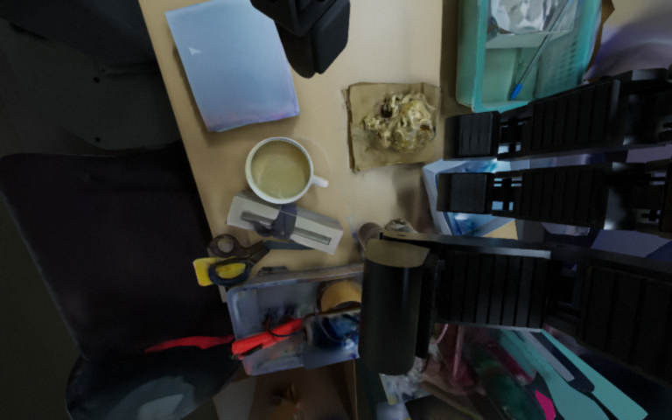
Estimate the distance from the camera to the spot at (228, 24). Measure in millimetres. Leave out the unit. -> 254
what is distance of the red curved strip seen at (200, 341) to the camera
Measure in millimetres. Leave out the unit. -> 567
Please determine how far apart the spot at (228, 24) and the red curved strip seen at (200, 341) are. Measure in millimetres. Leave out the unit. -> 679
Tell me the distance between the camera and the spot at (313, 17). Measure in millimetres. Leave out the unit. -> 67
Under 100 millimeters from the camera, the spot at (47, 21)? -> no
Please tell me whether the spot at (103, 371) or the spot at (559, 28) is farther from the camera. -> spot at (103, 371)
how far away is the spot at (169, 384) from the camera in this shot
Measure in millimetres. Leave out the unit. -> 498
